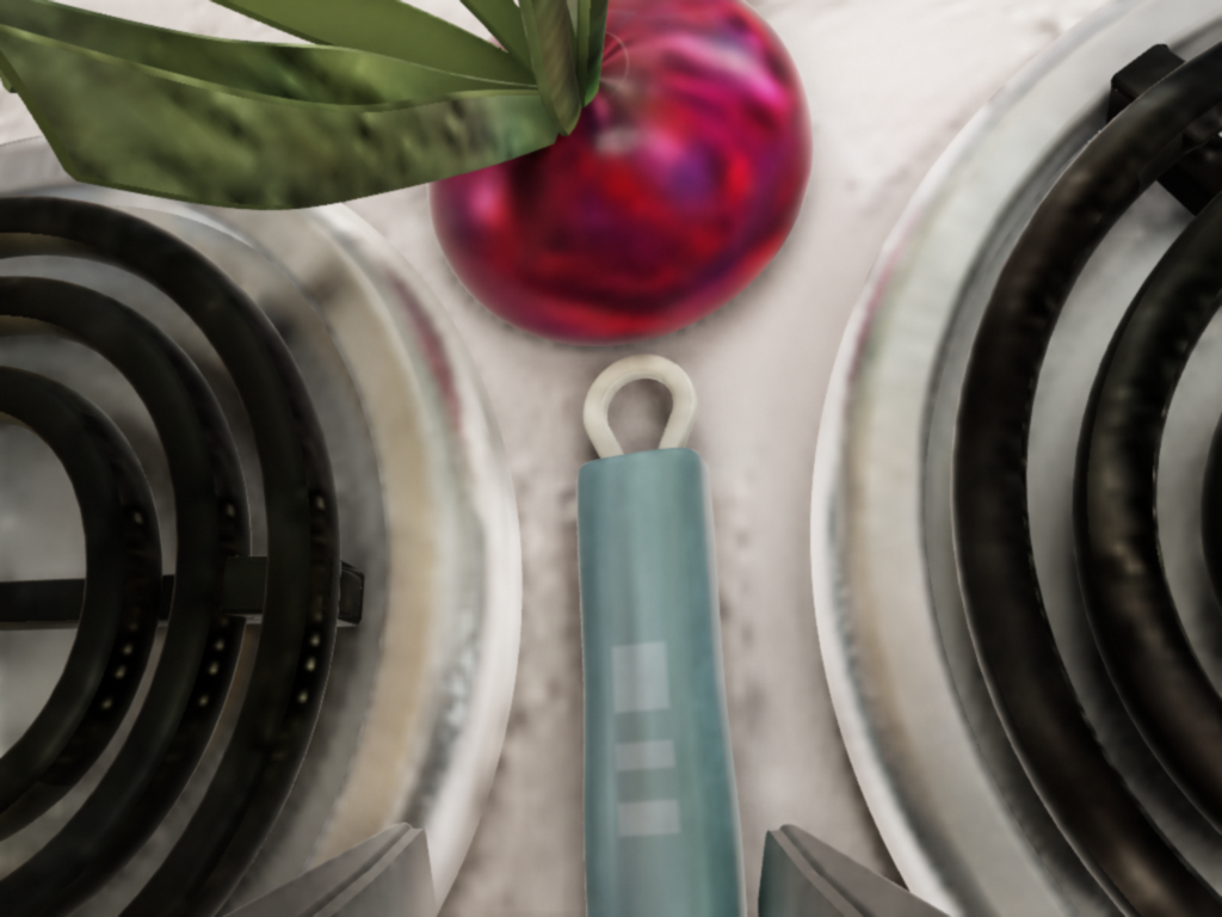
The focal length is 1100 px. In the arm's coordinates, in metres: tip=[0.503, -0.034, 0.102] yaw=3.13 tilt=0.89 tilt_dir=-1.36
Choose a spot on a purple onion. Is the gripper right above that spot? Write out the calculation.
Purple onion: pixel (586, 225)
Where the gripper would land: (614, 858)
Gap right in the image ~ -0.002 m
Gap up in the image ~ 0.066 m
Image right, in the arm's axes = (cos(yaw), sin(yaw)) = (cos(3.13), sin(3.13)) = (-1.000, 0.012)
Image up, in the arm's axes = (-sin(yaw), cos(yaw)) = (-0.012, -1.000)
Move = gap right * image right + gap up * image up = -0.002 * (-1.000, 0.012) + 0.066 * (-0.012, -1.000) = (0.001, -0.066) m
Target = tip + move = (0.503, -0.034) + (0.001, -0.066) = (0.504, -0.100) m
Length of the move = sqrt(0.001**2 + (-0.066)**2) = 0.066 m
Lined up (within 0.02 m)? 0.066 >= 0.02, so no
